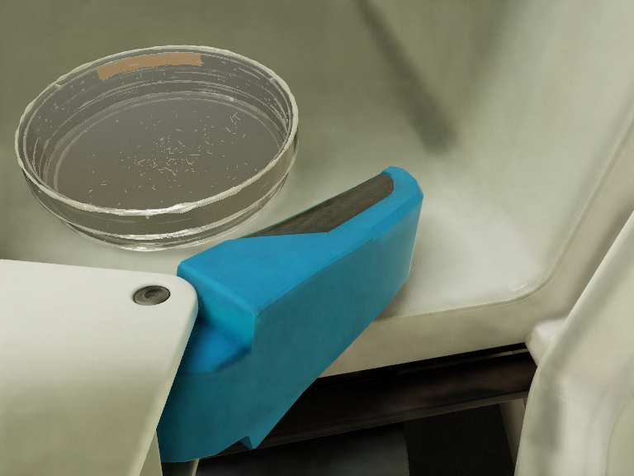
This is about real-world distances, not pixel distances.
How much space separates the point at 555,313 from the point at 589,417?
2.31 inches

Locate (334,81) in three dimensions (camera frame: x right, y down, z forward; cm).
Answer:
(0.9, -7.5, 26.7)

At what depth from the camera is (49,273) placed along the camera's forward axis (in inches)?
4.73

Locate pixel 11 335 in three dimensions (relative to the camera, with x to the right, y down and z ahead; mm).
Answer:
(-57, 18, 103)

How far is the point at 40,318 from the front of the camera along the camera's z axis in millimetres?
107

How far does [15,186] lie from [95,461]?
6.50 inches

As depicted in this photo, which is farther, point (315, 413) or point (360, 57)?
point (360, 57)

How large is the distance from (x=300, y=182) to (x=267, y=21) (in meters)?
0.132

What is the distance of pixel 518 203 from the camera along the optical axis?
0.185 m

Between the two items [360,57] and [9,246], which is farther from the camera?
[360,57]

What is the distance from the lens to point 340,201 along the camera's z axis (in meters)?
0.157

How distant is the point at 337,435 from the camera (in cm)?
21.8

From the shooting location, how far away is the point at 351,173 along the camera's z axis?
22.2 cm

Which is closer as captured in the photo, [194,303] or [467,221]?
[194,303]

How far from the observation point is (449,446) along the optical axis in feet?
1.258

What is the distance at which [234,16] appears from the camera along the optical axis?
0.308 meters

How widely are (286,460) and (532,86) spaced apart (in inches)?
6.22

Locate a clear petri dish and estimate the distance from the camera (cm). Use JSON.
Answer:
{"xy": [208, 140], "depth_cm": 19.5}
